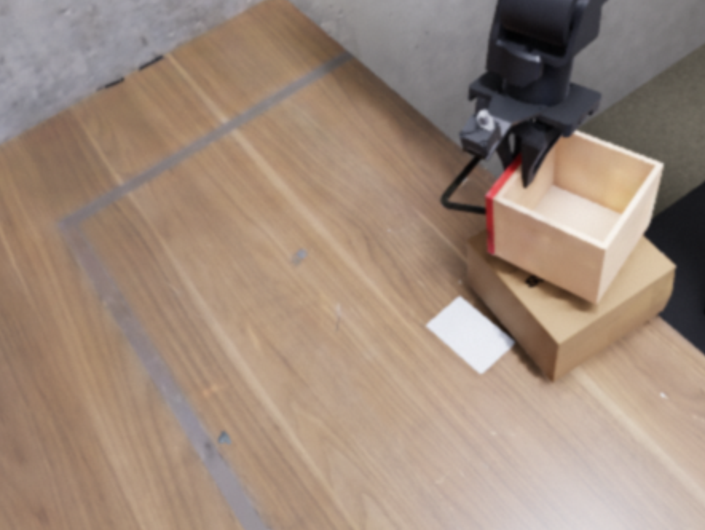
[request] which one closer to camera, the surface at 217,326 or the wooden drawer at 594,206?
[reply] the wooden drawer at 594,206
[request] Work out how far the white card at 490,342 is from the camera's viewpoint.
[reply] 825 millimeters
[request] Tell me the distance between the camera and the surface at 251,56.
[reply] 1184 millimeters
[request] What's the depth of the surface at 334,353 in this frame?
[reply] 856 millimeters
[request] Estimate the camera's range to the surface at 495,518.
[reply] 722 millimeters
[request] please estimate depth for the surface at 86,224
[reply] 1039 millimeters
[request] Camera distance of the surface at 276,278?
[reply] 930 millimeters
